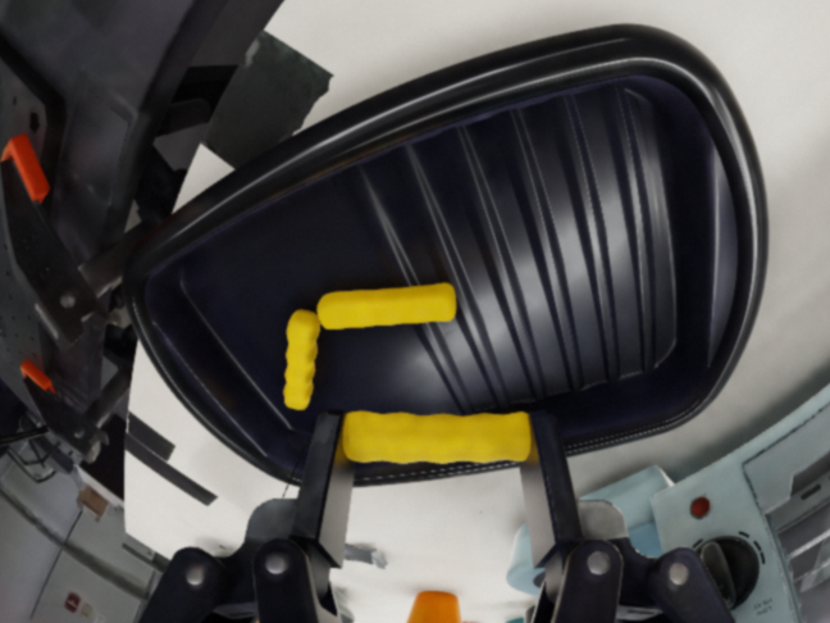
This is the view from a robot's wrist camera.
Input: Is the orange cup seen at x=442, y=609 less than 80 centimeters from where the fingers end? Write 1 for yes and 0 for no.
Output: 1
